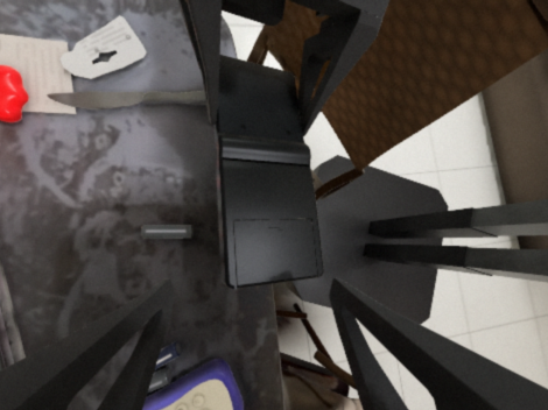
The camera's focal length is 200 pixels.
the 3d offset from hand to the white paper sheet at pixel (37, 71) in hand frame
Answer in cm.
Left by 22.5 cm; up by 12.9 cm; forward by 18.4 cm
The white packaging card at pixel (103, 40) — left of the gripper or not? (Y/N)
Y
How far would my fingertips travel in a straight line to get to the black battery-powered gadget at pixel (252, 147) in cm?
9.7 cm
In 3D, how far are the fingertips from the metal knife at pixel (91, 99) in cm?
26.4 cm
Along the approach vector, what's the offset from the TCP to the white packaging card in cm?
20.6 cm
